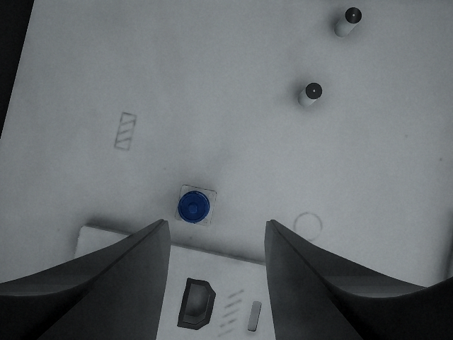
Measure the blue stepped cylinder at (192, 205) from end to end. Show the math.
Real size ≈ 1.3 cm
Opposite edges: (183, 196), (204, 217)
Size in pixels = √((204 − 183)² + (217 − 196)²) = 30 px
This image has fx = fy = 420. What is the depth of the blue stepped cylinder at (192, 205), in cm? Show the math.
Distance = focal length × real size ÷ size in pixels = 420 × 1.3 ÷ 30 = 18.2 cm
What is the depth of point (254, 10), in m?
0.211
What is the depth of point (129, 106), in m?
0.208
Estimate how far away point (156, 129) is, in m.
0.208
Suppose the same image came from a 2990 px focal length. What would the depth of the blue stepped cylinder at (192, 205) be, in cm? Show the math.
Distance = focal length × real size ÷ size in pixels = 2990 × 1.3 ÷ 30 = 129.6 cm
